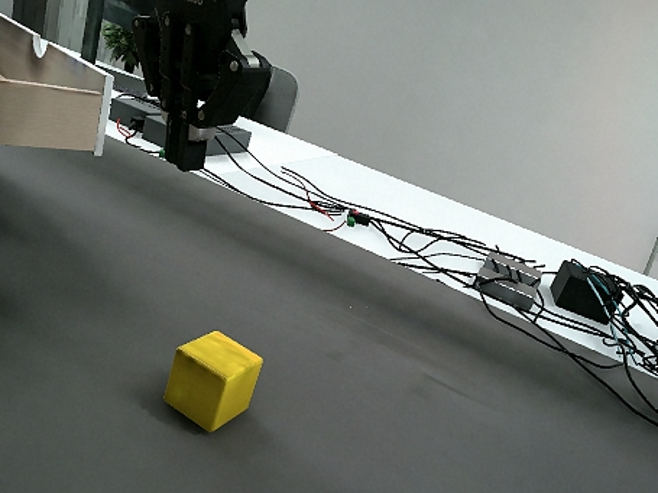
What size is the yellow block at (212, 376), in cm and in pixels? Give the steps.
True size ≈ 6.8 cm
Edges: (188, 417), (234, 341)
Apparent size = sqrt((234 - 188)^2 + (417 - 341)^2) = 89 px
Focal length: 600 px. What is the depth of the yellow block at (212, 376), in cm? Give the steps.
Distance = focal length * true size / apparent size = 600 * 6.8 / 89 = 45.8 cm
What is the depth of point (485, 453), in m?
0.53
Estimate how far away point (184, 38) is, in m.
0.40
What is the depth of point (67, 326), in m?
0.52
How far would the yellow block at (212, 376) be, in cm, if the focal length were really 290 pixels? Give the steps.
Distance = focal length * true size / apparent size = 290 * 6.8 / 89 = 22.2 cm
